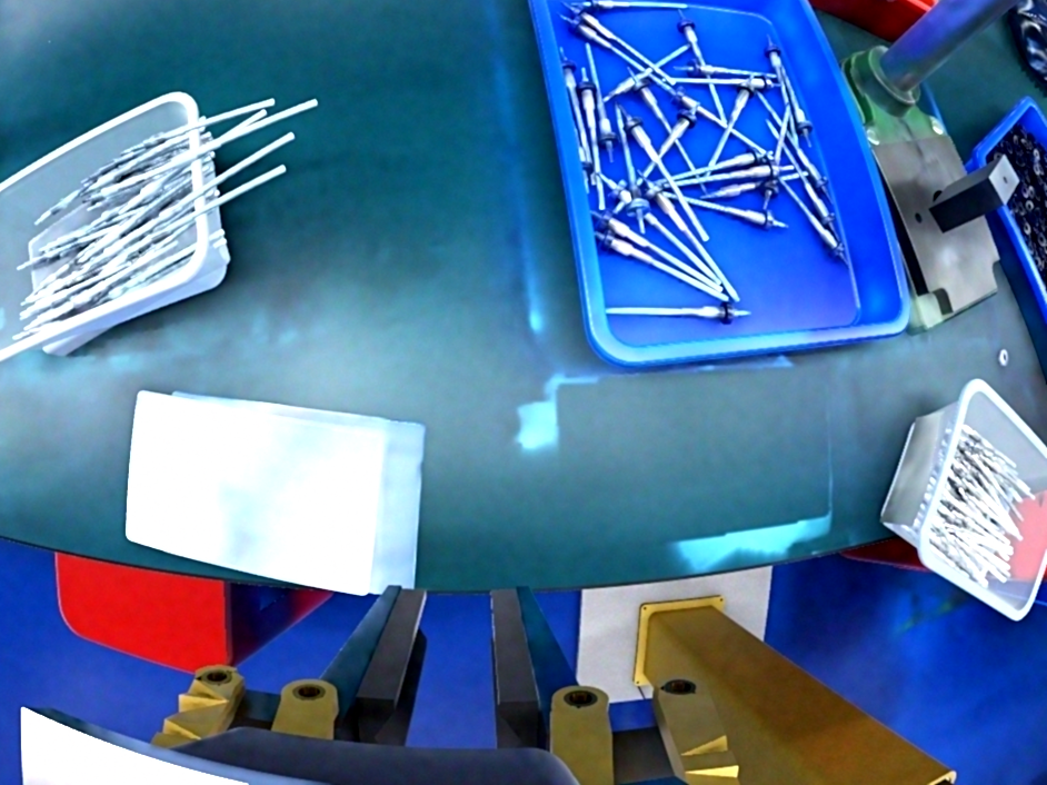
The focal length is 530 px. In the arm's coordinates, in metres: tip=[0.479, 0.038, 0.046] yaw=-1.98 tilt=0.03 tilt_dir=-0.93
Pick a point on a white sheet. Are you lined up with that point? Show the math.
White sheet: pixel (328, 498)
Going straight down, the gripper lands at: (463, 530)
Gap right in the picture ≈ -0.076 m
Gap up in the picture ≈ 0.017 m
Picture right, in the arm's axes = (cos(yaw), sin(yaw)) = (cos(-1.98), sin(-1.98)) = (-0.398, -0.917)
Picture up, in the arm's axes = (-sin(yaw), cos(yaw)) = (0.917, -0.398)
Move = gap right * picture right + gap up * picture up = -0.076 * (-0.398, -0.917) + 0.017 * (0.917, -0.398) = (0.046, 0.063) m
New position = tip + move = (0.479, 0.038) + (0.046, 0.063) = (0.525, 0.101) m
Distance to move = sqrt(0.046^2 + 0.063^2) = 0.078 m
Lined up (within 0.02 m)? 0.078 >= 0.02, so no
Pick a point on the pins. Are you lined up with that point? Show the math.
Pins: pixel (116, 268)
Going straight down, the gripper lands at: (463, 530)
Gap right in the picture ≈ -0.205 m
Gap up in the picture ≈ 0.146 m
Picture right, in the arm's axes = (cos(yaw), sin(yaw)) = (cos(-1.98), sin(-1.98)) = (-0.398, -0.917)
Picture up, in the arm's axes = (-sin(yaw), cos(yaw)) = (0.917, -0.398)
Move = gap right * picture right + gap up * picture up = -0.205 * (-0.398, -0.917) + 0.146 * (0.917, -0.398) = (0.215, 0.130) m
New position = tip + move = (0.479, 0.038) + (0.215, 0.130) = (0.694, 0.168) m
Distance to move = sqrt(0.215^2 + 0.130^2) = 0.251 m
Lined up (within 0.02 m)? 0.251 >= 0.02, so no
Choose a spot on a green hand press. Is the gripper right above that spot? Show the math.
Green hand press: pixel (937, 42)
Going straight down, the gripper lands at: (463, 530)
Gap right in the picture ≈ 0.323 m
Gap up in the picture ≈ 0.305 m
Picture right, in the arm's axes = (cos(yaw), sin(yaw)) = (cos(-1.98), sin(-1.98)) = (-0.398, -0.917)
Picture up, in the arm's axes = (-sin(yaw), cos(yaw)) = (0.917, -0.398)
Move = gap right * picture right + gap up * picture up = 0.323 * (-0.398, -0.917) + 0.305 * (0.917, -0.398) = (0.151, -0.418) m
New position = tip + move = (0.479, 0.038) + (0.151, -0.418) = (0.630, -0.380) m
Distance to move = sqrt(0.151^2 + (-0.418)^2) = 0.444 m
Lined up (within 0.02 m)? 0.444 >= 0.02, so no
